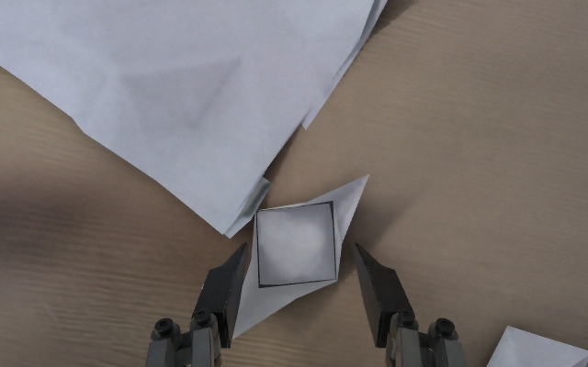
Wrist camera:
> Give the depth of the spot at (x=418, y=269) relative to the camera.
19.9 cm.
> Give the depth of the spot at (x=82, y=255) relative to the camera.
19.9 cm.
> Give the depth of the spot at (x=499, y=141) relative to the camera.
20.2 cm.
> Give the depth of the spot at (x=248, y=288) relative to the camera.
17.7 cm.
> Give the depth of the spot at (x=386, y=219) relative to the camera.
20.0 cm.
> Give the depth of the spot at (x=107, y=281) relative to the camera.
19.8 cm.
